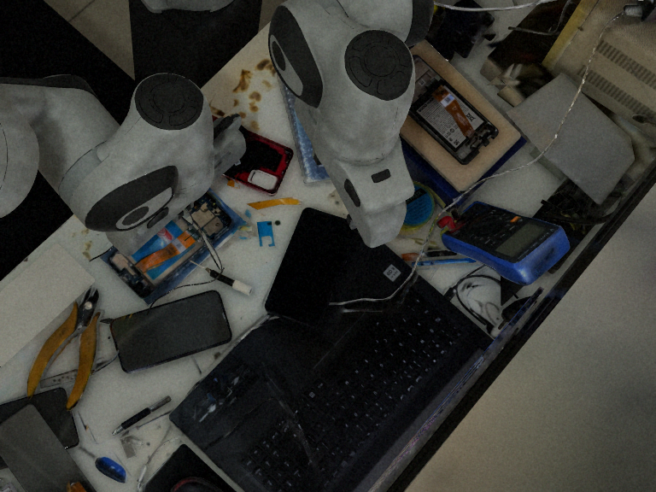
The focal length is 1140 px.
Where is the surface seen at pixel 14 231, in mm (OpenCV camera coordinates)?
(-481, -22, 1754)

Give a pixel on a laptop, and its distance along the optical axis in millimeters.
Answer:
(285, 407), 1426 millimeters

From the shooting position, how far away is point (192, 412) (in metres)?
1.410

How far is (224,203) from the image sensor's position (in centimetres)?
151.6

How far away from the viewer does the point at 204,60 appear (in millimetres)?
1693

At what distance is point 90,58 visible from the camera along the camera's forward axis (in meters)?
1.861

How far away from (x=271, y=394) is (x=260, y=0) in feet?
2.031

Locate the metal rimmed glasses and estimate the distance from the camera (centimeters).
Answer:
[217,260], 140.3 centimeters

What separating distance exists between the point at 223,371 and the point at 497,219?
15.75 inches

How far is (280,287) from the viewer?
57.80 inches

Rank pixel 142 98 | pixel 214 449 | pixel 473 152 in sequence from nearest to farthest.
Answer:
pixel 142 98
pixel 214 449
pixel 473 152

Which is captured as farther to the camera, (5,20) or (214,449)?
(5,20)

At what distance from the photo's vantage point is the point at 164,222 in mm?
1355

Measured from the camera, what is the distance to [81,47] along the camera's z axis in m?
1.866

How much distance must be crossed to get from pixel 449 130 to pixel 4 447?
27.02 inches

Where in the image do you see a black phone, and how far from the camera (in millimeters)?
[55,405], 1399 millimeters

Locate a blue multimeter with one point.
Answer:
[511, 255]

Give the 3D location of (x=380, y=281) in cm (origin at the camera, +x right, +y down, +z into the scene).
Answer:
(6.9, 4.6, 149.5)

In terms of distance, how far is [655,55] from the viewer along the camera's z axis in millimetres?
1431

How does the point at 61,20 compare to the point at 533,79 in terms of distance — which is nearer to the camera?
the point at 533,79

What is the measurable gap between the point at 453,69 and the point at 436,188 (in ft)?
0.542
